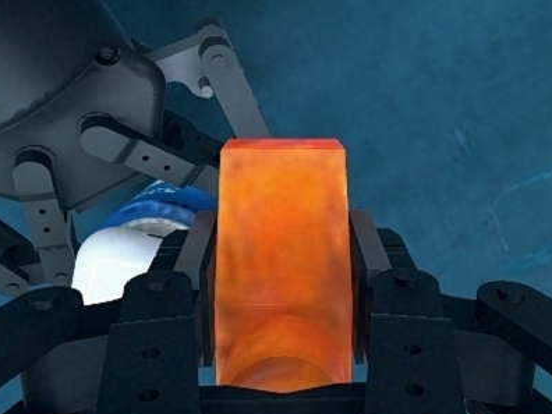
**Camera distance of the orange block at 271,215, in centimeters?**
The orange block at 271,215 sits about 13.9 centimetres away.

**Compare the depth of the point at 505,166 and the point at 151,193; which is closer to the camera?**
Closer: the point at 151,193

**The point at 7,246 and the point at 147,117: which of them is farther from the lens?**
I'd go with the point at 7,246.

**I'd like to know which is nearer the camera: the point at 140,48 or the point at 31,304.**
The point at 31,304 is in front.

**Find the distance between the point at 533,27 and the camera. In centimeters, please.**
I'd say 32.5 centimetres.

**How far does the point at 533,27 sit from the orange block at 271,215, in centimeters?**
Around 25.4 centimetres.

